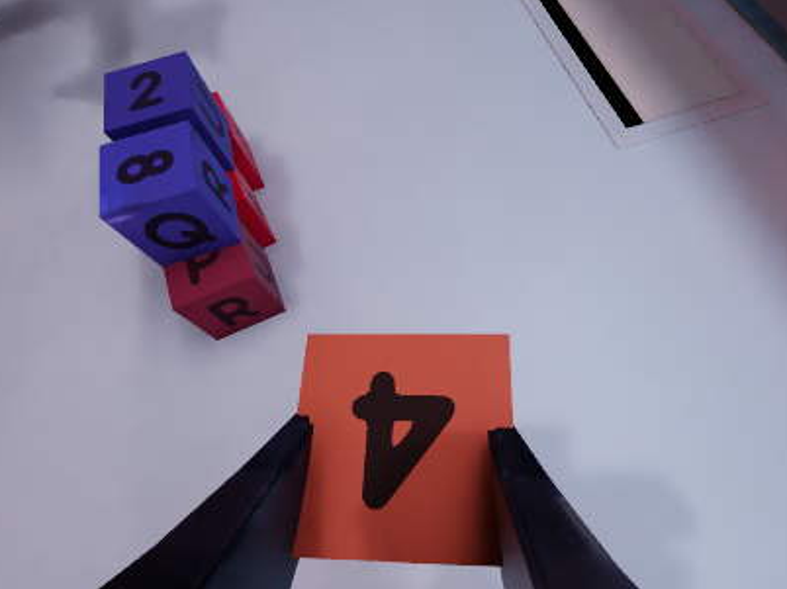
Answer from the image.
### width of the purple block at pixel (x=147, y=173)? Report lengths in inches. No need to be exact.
about 3 inches

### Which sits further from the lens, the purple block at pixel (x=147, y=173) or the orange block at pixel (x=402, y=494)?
the purple block

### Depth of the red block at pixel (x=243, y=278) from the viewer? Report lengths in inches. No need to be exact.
about 10 inches

